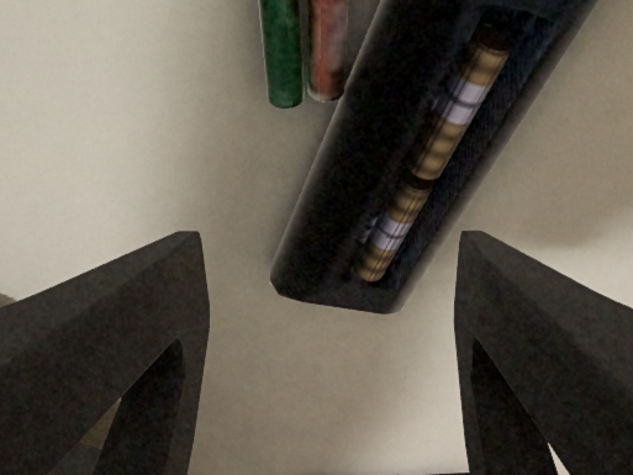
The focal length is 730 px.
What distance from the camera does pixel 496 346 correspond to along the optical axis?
70 mm

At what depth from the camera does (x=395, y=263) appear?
0.262 meters

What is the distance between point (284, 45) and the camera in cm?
18.8

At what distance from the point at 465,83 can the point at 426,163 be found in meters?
0.030

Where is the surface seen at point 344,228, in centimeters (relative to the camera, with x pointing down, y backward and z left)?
(-0.3, -23.0, -0.9)

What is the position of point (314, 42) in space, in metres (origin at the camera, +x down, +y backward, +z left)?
(-0.051, -0.189, 0.000)

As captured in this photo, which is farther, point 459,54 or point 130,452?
point 459,54

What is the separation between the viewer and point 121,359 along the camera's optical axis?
0.213 ft

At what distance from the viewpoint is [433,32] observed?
0.568 ft

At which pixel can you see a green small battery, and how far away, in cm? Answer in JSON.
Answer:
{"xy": [284, 36], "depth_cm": 18.6}

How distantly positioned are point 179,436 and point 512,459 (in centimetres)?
3.7

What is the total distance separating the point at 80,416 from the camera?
0.057 m

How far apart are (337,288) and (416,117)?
8.1cm

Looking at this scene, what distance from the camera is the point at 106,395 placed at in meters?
0.062

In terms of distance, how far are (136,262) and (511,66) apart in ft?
0.482

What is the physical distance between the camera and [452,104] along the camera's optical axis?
0.631ft

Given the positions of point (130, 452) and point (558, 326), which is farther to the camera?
point (130, 452)
